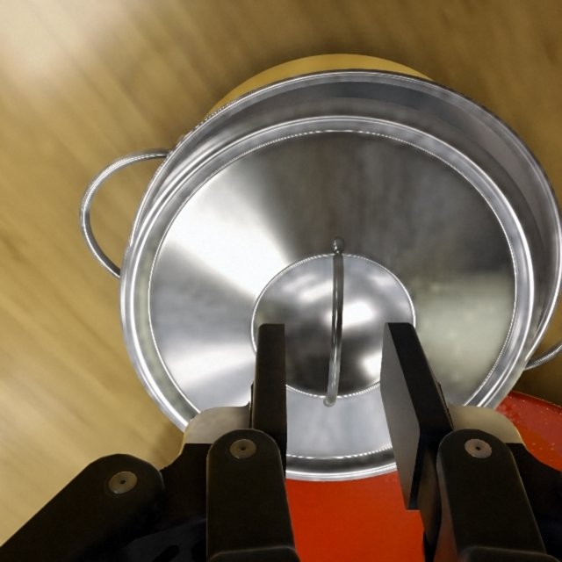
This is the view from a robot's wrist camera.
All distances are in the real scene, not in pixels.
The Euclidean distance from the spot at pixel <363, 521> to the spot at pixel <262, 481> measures 22 cm.
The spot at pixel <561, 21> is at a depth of 17 cm.
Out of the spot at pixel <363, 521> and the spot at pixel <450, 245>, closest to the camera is the spot at pixel <450, 245>.
